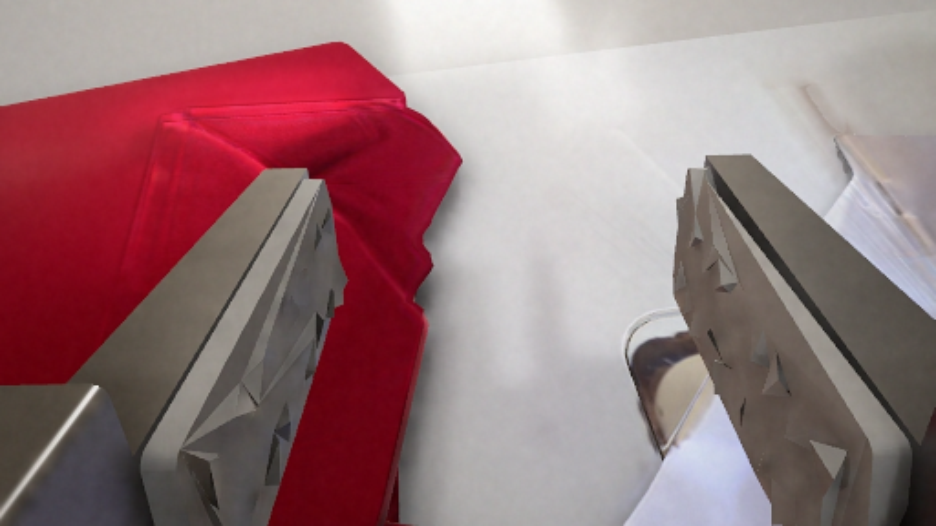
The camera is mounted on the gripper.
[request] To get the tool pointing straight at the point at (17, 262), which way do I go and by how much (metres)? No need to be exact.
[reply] 0.11 meters left and 0.05 meters down.
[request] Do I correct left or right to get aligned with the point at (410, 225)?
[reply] Should be left.
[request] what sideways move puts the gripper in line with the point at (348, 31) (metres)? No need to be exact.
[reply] Roughly 0.06 meters left for the point at (348, 31).
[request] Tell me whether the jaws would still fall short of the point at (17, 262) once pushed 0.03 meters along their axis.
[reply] Yes.
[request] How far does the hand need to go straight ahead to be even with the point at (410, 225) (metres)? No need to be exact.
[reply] That'd be 0.11 meters.
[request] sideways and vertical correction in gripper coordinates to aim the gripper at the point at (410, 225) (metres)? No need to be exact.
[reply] Shift 0.02 meters left and 0.06 meters down.
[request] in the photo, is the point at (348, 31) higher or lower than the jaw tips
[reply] The point at (348, 31) is higher in the photo.
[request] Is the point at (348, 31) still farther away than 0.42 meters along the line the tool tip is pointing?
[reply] No.
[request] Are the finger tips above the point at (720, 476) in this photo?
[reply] Yes.
